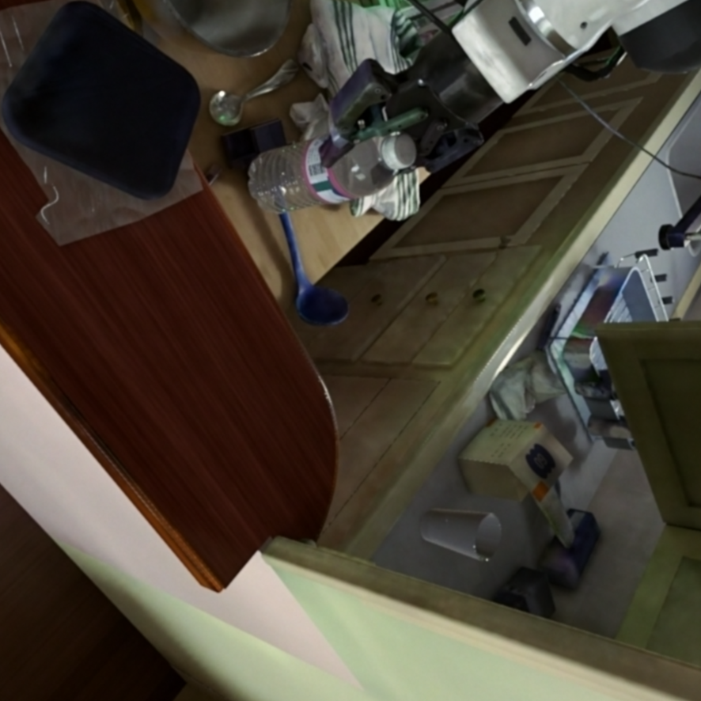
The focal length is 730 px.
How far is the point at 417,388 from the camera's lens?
5.075 ft

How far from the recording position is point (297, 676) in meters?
1.167

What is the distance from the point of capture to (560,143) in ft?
7.696

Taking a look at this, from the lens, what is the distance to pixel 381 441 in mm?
1446

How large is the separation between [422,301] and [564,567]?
717mm

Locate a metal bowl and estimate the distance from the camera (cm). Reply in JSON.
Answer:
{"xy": [221, 21], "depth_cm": 97.1}

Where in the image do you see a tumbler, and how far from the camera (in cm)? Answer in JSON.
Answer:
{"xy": [483, 543], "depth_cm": 127.7}

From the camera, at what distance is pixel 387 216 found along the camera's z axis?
1.184 m

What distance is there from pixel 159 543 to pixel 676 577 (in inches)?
32.23

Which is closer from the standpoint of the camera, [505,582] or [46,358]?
[46,358]

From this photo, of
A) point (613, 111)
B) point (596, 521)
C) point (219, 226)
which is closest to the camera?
point (219, 226)

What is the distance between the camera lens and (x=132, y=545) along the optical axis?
1.259m

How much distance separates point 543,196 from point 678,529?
1127mm

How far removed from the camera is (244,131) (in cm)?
99.9

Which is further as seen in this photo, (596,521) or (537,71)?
(596,521)

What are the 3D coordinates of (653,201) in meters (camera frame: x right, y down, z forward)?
(0.824, -0.406, 1.967)

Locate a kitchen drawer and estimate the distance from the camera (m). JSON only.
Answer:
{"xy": [406, 283], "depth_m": 1.965}

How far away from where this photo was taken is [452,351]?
5.166ft

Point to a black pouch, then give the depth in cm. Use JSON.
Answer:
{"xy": [92, 59], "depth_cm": 68.2}

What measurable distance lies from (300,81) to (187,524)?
0.671m

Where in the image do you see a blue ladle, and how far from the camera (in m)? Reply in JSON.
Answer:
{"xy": [331, 307], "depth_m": 1.107}

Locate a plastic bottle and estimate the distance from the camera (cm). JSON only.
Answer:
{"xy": [285, 168], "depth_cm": 69.3}

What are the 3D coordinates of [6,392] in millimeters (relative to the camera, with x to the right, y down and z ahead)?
(-506, 62, 1079)
